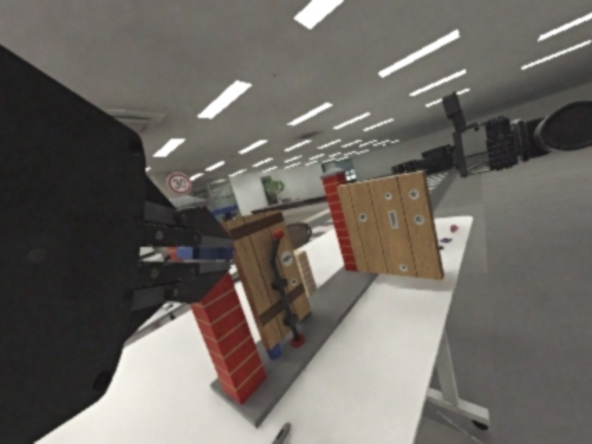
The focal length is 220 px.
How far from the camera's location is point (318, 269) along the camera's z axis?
2.062 feet

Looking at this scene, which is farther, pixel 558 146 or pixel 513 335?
pixel 513 335

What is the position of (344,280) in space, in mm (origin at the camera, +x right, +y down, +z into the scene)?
(119, 136, 487)

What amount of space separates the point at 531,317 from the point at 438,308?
1431 mm

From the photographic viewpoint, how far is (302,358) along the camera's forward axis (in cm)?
30.3

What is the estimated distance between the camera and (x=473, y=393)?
85.8cm

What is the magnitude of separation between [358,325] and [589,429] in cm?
109.3

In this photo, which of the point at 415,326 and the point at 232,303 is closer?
the point at 232,303

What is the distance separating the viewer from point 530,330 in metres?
1.025

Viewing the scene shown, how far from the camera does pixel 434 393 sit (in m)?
0.836

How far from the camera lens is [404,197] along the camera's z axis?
34.7cm

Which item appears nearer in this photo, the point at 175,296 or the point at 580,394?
the point at 175,296

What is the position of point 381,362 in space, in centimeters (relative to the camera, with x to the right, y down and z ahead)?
(11.3, 17.9, 26.4)

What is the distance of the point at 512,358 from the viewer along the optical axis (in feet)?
3.053

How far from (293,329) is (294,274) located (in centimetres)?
8.3

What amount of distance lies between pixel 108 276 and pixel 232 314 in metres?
0.224

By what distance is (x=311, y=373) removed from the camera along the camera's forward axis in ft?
0.938
